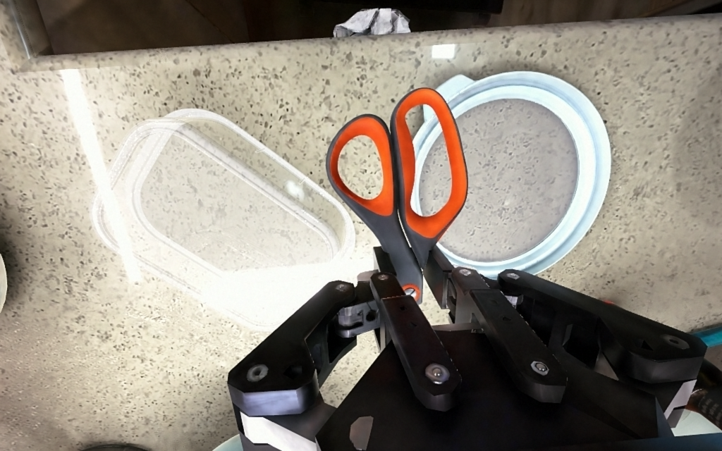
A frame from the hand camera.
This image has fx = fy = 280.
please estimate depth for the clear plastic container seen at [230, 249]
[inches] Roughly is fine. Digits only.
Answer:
8
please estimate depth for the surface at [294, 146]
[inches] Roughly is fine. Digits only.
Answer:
10
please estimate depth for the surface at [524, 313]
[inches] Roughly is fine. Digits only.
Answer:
5
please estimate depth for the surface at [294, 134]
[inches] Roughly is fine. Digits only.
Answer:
9
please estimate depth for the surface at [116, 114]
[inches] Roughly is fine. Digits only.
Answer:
9
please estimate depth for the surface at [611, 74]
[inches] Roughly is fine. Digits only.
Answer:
9
